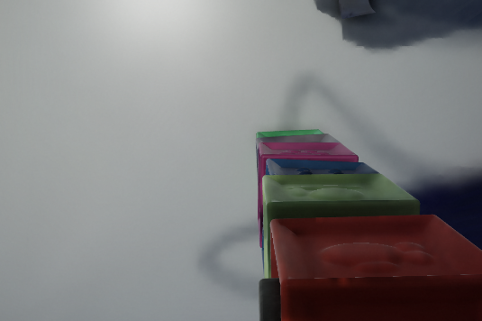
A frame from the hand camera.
Query: Self-check: in my camera frame, up or down to aim at the magenta cube @ (271, 149)?
Result: Up.
Query: I'd like the distance from the camera to the magenta cube @ (271, 149).
Result: 33.3 cm.
Query: Test item: indicate whether the magenta cube @ (271, 149) is located left or right of the gripper.
Result: Left.
